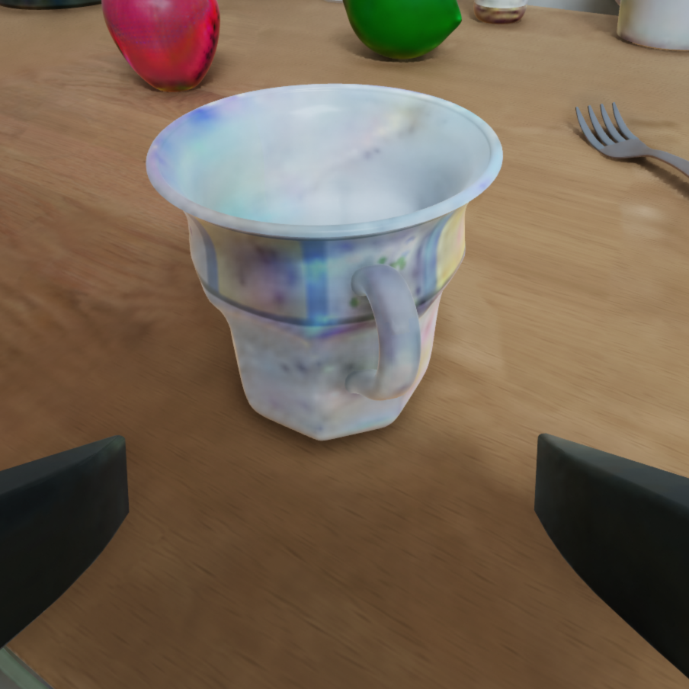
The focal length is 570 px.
Where along the depth axis is the silver fork near <620, 148>, counting from the camera?
0.323 m
Report the depth value at the spot at <642, 70>.
0.432 m
The red apple near <169, 57> and the white patterned cup near <333, 213>: distance?
0.257 m
Give me the range from the camera to the white patterned cup near <333, 213>.
0.185 m
How far is the red apple near <169, 57> from where the picture was taken?
0.370 m
Compared to the spot at <644, 285>, how much farther from the lens is the green lime near <404, 24>?
0.184 m
